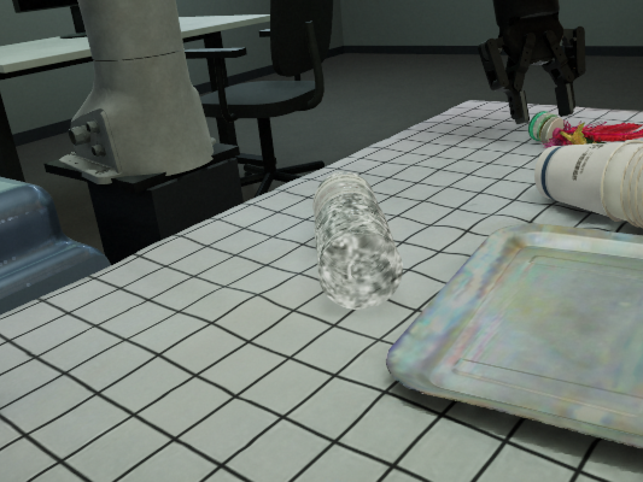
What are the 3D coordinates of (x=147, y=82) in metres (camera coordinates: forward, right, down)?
(0.802, -0.204, -0.187)

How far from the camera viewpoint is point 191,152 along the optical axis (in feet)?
2.776

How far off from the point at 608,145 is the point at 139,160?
529 mm

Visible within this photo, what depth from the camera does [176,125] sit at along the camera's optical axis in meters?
0.830

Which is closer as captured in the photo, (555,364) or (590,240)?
(555,364)

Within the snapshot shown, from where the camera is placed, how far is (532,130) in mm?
832

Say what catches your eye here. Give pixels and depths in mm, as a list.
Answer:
- clear plastic bottle (339, 215): 508 mm
- colourful feather shuttlecock (550, 123): 812 mm
- silver metal tray (568, 357): 403 mm

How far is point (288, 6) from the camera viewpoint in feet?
8.115

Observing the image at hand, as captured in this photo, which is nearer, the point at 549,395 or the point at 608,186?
the point at 549,395

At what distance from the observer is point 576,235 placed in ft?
1.782

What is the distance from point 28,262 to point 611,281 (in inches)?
23.27

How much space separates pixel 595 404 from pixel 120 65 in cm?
64.6

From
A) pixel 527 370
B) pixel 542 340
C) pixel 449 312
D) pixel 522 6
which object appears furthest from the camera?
pixel 522 6

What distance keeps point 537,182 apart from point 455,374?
30.5 centimetres

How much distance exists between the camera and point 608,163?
56.3 centimetres

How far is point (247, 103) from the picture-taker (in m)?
2.640

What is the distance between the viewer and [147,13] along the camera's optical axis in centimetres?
77.8

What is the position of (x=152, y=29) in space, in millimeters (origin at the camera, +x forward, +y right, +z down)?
(786, -195, -245)
